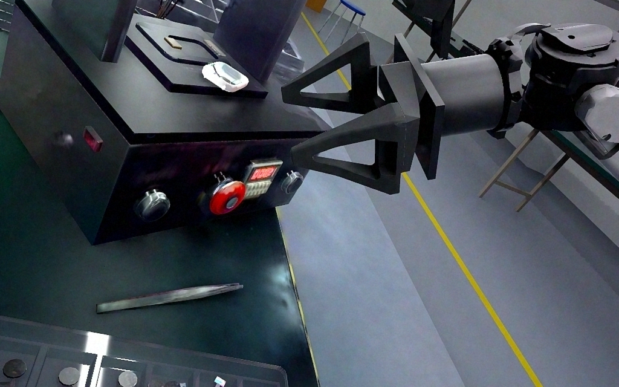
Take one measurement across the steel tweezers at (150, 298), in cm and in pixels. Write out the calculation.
Real size ≈ 13.0 cm
Edge pixels: (96, 307), (242, 285)
Size in pixels = √((242 - 96)² + (307 - 285)²) = 148 px
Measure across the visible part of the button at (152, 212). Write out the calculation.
Real size ≈ 2.3 cm
Edge pixels: (145, 219), (166, 202)
Size in pixels = √((166 - 145)² + (219 - 202)²) = 27 px
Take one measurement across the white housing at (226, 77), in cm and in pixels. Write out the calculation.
Real size ≈ 4.2 cm
Edge pixels: (206, 64), (242, 88)
Size in pixels = √((242 - 206)² + (88 - 64)²) = 43 px
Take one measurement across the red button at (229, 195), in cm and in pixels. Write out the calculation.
Real size ≈ 4.1 cm
Edge pixels: (213, 212), (242, 182)
Size in pixels = √((242 - 213)² + (212 - 182)²) = 42 px
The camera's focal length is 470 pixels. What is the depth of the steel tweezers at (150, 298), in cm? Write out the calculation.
Distance from the camera = focal length × real size / size in pixels = 470 × 13.0 / 148 = 41.3 cm
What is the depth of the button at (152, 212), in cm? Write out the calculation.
Distance from the camera = focal length × real size / size in pixels = 470 × 2.3 / 27 = 40.0 cm
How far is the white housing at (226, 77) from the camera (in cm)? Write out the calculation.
Distance from the camera = focal length × real size / size in pixels = 470 × 4.2 / 43 = 45.9 cm
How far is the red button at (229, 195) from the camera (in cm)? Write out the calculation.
Distance from the camera = focal length × real size / size in pixels = 470 × 4.1 / 42 = 45.9 cm
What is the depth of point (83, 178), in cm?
39.7
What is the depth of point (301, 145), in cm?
31.8
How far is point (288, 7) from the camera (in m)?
0.53
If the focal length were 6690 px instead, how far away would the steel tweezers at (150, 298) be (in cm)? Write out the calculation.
Distance from the camera = focal length × real size / size in pixels = 6690 × 13.0 / 148 = 587.6 cm
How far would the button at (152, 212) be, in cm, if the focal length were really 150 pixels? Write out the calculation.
Distance from the camera = focal length × real size / size in pixels = 150 × 2.3 / 27 = 12.8 cm
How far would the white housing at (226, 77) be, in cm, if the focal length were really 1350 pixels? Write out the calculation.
Distance from the camera = focal length × real size / size in pixels = 1350 × 4.2 / 43 = 131.9 cm
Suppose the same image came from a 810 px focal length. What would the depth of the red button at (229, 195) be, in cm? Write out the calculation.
Distance from the camera = focal length × real size / size in pixels = 810 × 4.1 / 42 = 79.1 cm
